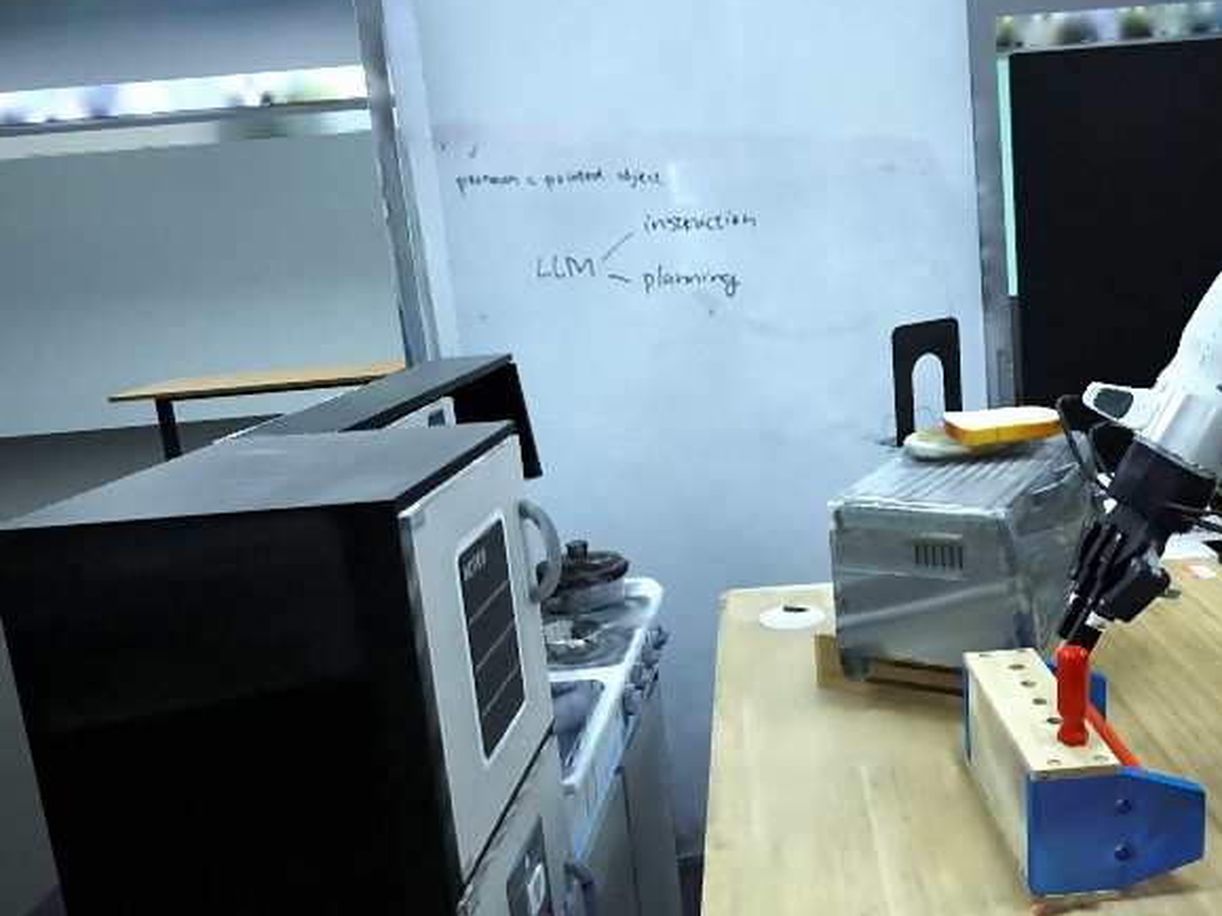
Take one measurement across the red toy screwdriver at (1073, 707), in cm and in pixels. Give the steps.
Real size ≈ 8.3 cm
Edge pixels: (1073, 646), (1073, 747)
Size in the image = 747 − 646 = 101 px
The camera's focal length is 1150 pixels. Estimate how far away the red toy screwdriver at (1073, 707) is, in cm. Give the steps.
Distance from the camera = focal length × real size / size in the image = 1150 × 8.3 / 101 = 94.5 cm
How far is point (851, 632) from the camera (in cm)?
127.9
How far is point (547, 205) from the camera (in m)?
1.984
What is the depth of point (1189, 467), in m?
0.914
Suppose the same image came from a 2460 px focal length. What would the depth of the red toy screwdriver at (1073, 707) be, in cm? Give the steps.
Distance from the camera = focal length × real size / size in the image = 2460 × 8.3 / 101 = 202.2 cm
